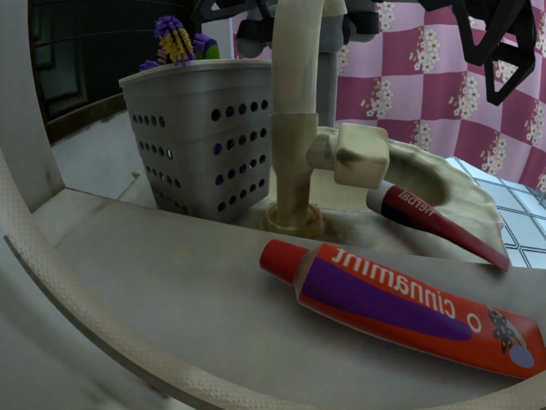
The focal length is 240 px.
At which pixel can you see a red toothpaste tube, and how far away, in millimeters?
(417, 213), 162 millimeters

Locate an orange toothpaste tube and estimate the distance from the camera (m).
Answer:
(351,292), 0.082 m

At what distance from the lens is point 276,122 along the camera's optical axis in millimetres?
148

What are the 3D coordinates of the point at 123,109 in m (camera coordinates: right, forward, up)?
(-0.507, 0.644, 0.324)

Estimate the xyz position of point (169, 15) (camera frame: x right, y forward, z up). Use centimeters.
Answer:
(-49.6, 79.9, 90.8)

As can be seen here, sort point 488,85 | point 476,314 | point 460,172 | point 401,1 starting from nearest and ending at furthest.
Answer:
point 476,314
point 488,85
point 460,172
point 401,1

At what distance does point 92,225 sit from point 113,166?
2.134 ft

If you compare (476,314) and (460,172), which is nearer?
(476,314)

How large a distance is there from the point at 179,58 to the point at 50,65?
0.771 meters

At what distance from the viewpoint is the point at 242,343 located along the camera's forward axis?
0.297 feet

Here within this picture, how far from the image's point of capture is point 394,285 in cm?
8.2

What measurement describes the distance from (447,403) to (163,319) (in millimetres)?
137

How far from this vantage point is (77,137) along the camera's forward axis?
0.502 meters

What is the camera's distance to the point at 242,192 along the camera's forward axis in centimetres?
24.4

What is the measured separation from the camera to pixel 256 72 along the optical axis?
6.26 inches

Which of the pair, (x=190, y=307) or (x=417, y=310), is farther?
(x=190, y=307)

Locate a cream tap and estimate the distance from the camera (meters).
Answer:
[297, 59], 0.121 meters

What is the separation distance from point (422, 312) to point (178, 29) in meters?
0.178

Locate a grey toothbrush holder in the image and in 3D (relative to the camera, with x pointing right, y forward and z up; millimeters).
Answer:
(195,181), at (-55, 161, 17)

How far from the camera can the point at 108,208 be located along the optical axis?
0.180 metres

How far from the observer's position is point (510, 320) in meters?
0.068
